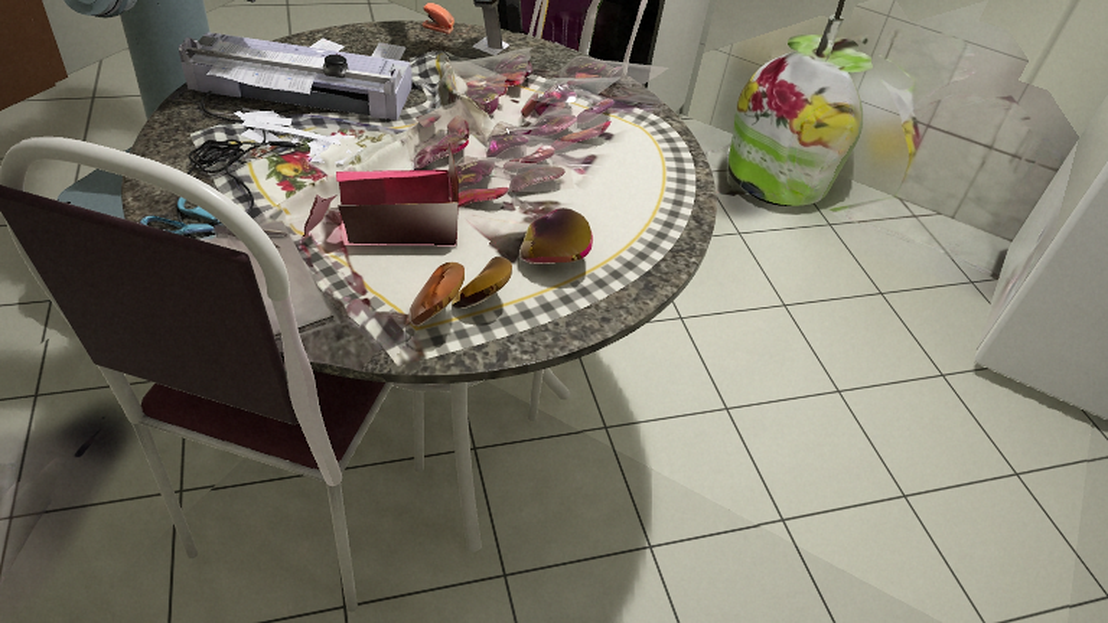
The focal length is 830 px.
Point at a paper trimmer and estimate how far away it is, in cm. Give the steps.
Position in the image: (362, 87)
Edge pixels: (180, 58), (409, 92)
Apparent size = sqrt((409 - 180)^2 + (92 - 58)^2) = 232 px
True size: about 40.1 cm
Depth = focal length * true size / apparent size = 830 * 40.1 / 232 = 143.5 cm
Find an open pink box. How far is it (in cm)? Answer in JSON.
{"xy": [367, 218], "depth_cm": 123.4}
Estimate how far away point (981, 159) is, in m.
2.668
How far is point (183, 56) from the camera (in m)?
1.470
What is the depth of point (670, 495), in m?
1.935
